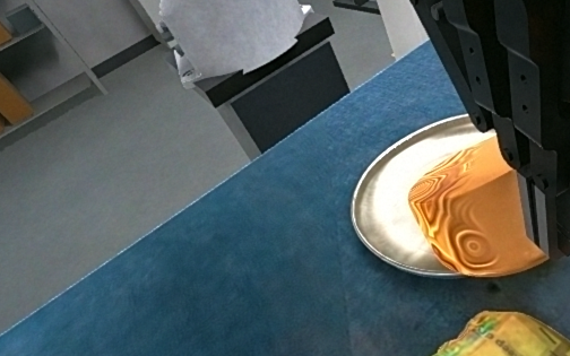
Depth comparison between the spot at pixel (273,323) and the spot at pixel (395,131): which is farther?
The spot at pixel (395,131).
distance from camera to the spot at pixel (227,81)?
Around 529 mm.
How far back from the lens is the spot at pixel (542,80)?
Around 95 mm.
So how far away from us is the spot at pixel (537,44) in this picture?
Around 89 mm.
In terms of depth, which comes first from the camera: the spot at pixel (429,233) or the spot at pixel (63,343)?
The spot at pixel (429,233).
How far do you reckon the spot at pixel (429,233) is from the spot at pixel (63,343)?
Around 262 mm.
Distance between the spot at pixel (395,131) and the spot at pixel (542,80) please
Around 253 mm.
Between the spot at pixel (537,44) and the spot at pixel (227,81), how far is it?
Around 459 mm.
